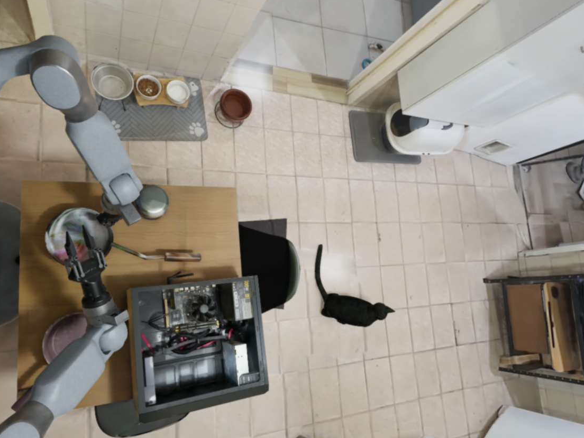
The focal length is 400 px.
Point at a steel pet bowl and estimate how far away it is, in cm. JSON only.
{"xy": [106, 79], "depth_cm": 210.1}
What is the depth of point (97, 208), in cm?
138.2
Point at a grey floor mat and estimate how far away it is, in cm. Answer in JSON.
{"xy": [358, 156], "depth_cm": 286.7}
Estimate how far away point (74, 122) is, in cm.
88.0
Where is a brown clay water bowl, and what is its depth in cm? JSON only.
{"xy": [230, 107], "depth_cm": 238.4}
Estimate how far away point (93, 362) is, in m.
0.969
